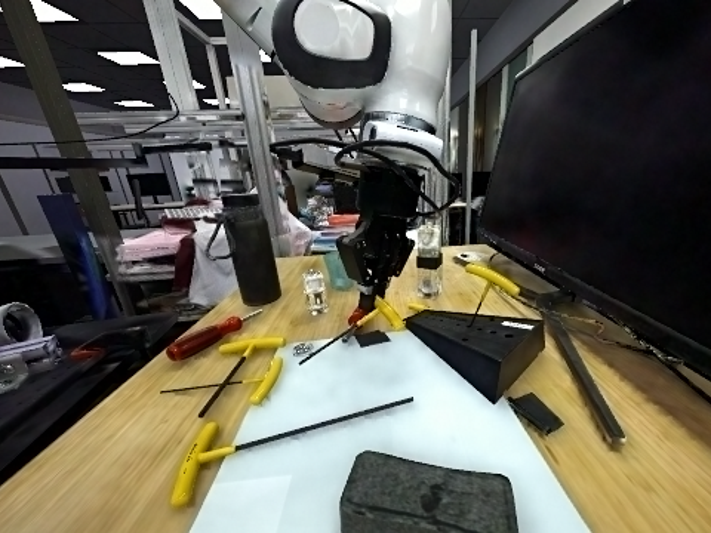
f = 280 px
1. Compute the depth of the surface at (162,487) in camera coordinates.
283 millimeters.
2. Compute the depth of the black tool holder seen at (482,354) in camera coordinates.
310 millimeters.
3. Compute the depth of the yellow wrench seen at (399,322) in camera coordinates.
324 millimeters.
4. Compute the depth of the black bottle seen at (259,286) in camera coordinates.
628 millimeters.
